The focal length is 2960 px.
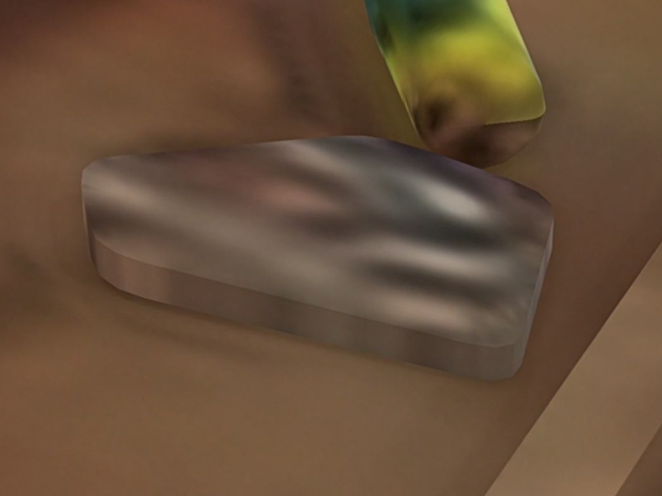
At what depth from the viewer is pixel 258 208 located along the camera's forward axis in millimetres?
558

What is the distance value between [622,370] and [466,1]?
114 millimetres

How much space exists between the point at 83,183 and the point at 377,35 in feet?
0.247

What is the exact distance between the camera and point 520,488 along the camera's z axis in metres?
0.478

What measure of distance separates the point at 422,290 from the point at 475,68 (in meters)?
0.053

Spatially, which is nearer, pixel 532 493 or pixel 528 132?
pixel 532 493

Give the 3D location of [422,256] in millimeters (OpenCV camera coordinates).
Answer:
(17, 2, 548)

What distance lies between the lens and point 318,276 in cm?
54.4

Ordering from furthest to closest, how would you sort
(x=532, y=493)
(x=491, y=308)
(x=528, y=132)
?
(x=528, y=132) > (x=491, y=308) > (x=532, y=493)

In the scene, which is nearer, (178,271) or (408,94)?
(178,271)

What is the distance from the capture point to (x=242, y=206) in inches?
21.99

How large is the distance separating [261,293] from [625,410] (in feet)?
0.268

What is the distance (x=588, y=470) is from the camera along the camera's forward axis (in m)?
0.481

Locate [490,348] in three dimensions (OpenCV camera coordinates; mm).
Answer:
(29, 18, 533)

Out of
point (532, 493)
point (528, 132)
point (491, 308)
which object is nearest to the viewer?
point (532, 493)

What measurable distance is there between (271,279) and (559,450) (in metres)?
0.082

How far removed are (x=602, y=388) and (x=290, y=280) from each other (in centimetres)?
7.3

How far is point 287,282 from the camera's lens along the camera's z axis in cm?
54.4

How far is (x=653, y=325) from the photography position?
51.1 cm

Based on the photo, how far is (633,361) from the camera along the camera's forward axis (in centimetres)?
50.3

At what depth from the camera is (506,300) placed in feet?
1.775

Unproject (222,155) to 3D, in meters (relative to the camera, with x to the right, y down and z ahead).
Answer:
(-0.021, -0.018, 0.573)

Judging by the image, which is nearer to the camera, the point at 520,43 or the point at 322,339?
the point at 322,339
